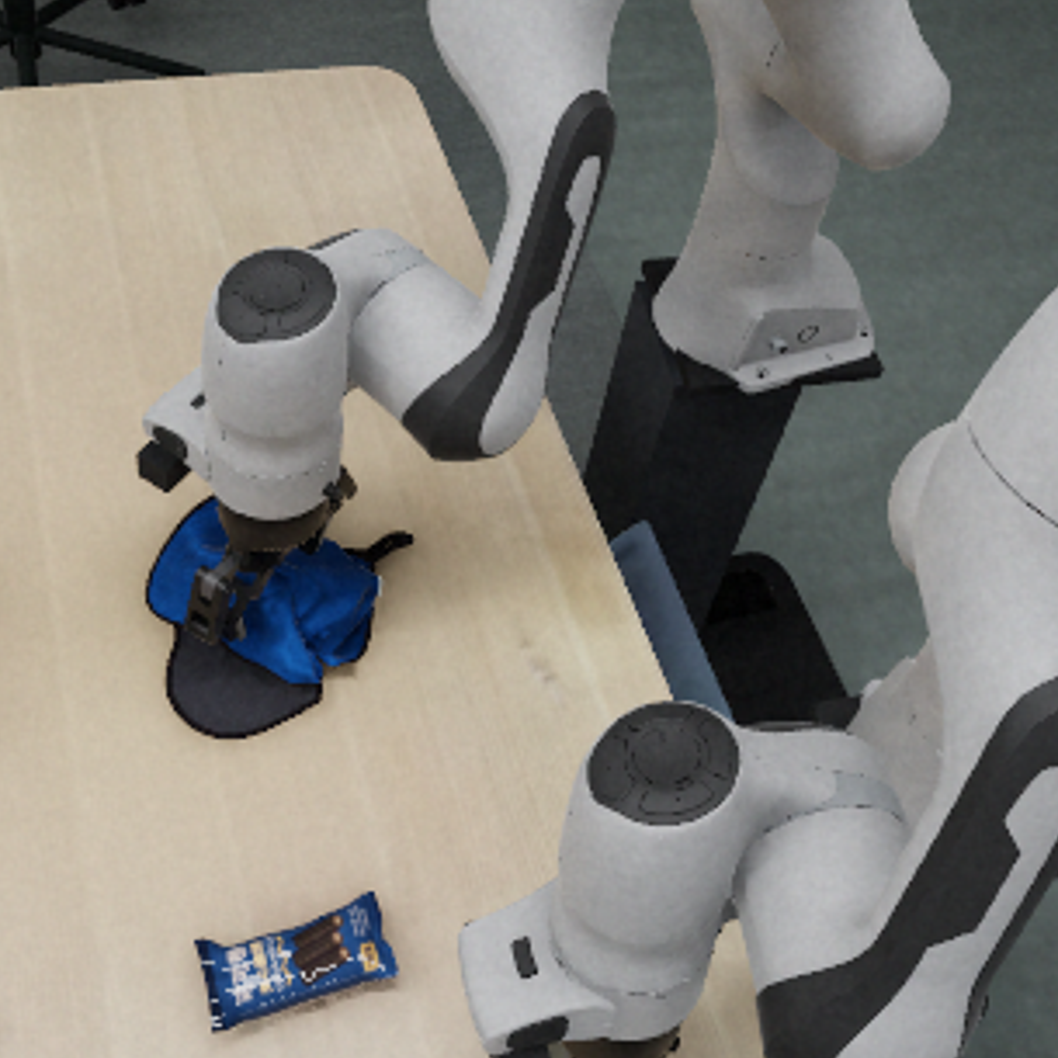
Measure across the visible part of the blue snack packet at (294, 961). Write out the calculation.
True size ≈ 11.3 cm
Edge pixels: (205, 986), (384, 936)
Size in pixels = √((384 − 205)² + (986 − 936)²) = 186 px
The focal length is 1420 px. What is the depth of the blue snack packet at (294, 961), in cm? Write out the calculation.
Distance = focal length × true size / size in pixels = 1420 × 11.3 / 186 = 86.3 cm
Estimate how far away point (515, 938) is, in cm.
73.6
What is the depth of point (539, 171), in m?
0.84
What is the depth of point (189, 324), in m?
1.27
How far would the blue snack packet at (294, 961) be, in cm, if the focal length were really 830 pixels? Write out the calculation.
Distance = focal length × true size / size in pixels = 830 × 11.3 / 186 = 50.4 cm
